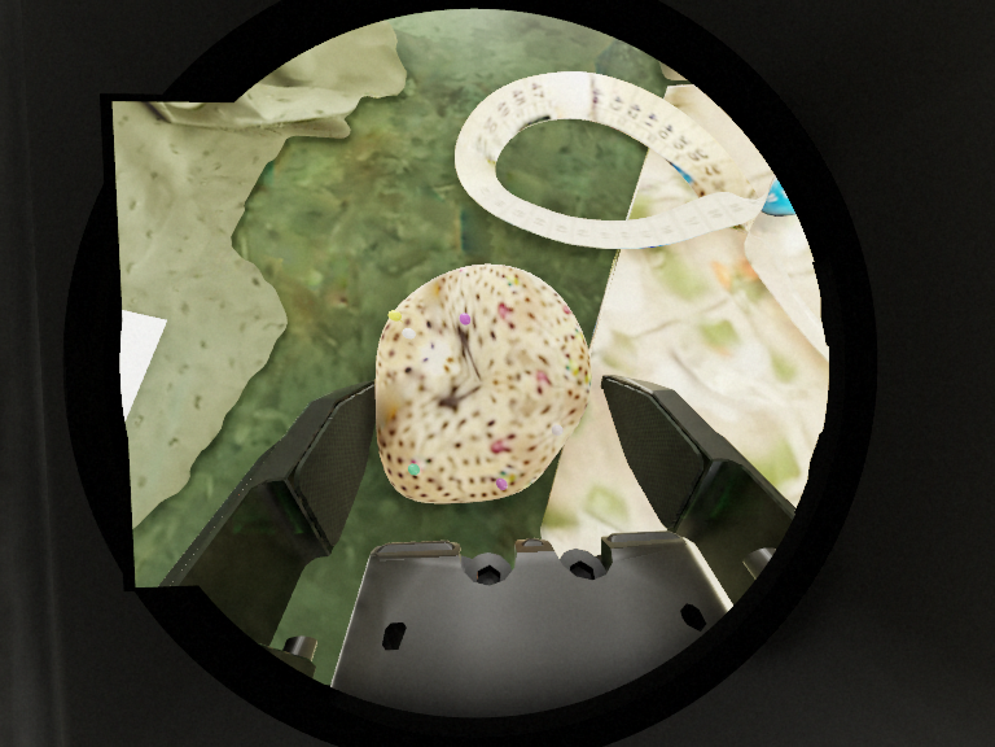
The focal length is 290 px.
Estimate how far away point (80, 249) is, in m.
0.011
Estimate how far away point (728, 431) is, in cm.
12.5
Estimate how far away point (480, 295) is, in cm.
9.9
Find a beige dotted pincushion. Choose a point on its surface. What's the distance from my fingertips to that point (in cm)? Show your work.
Where the fingertips would meet: pixel (494, 386), depth ≈ 11.2 cm
Beige dotted pincushion: pixel (487, 415), depth ≈ 9.6 cm
Ahead = object depth − fingertip depth = 9.6 − 11.2 = -1.6 cm
Right of the fingertips ≈ -0.2 cm
Down from the fingertips ≈ 0.9 cm
Distance = √(ahead² + right² + down²) = √((-1.6)² + (-0.2)² + 0.9²) = 1.8 cm
